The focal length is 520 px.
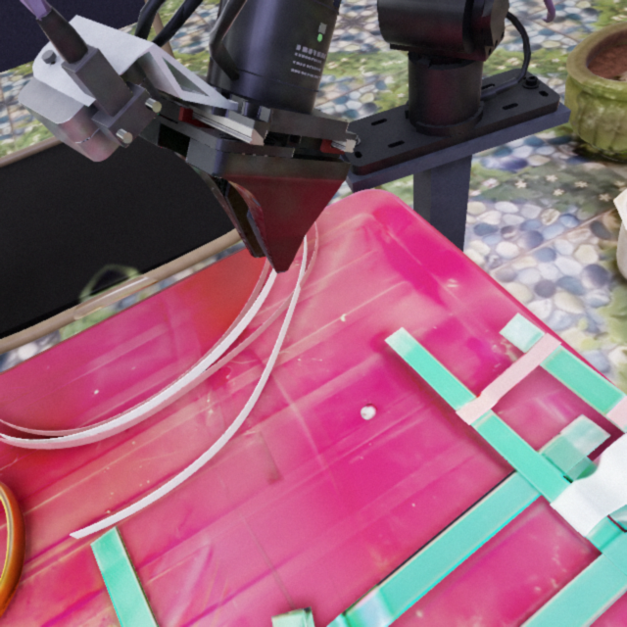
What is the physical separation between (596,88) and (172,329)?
1028 millimetres

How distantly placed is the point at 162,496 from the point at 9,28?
32.59 inches

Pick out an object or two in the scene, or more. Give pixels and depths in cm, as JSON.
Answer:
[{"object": "white strip", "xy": [77, 535], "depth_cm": 30.6}, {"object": "brown handled scissors", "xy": [10, 581], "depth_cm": 29.1}]

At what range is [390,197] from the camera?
0.441 m

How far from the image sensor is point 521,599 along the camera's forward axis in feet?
0.846

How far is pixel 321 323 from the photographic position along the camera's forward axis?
375 mm

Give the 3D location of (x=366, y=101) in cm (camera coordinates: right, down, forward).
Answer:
(15.3, -60.9, 150.2)

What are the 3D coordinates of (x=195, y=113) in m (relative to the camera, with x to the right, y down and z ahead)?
(-0.055, -0.094, 0.245)

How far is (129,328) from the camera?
15.88 inches

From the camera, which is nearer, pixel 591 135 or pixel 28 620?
pixel 28 620

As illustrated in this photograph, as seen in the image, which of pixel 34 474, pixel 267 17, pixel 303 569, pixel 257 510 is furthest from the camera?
pixel 34 474

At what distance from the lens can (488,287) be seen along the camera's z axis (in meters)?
0.371

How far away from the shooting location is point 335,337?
366mm

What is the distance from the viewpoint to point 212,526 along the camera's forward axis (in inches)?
11.90

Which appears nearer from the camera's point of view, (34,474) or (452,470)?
(452,470)

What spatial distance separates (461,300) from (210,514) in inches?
8.55

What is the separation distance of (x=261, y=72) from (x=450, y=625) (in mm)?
281

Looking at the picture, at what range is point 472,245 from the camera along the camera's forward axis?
3.553 ft
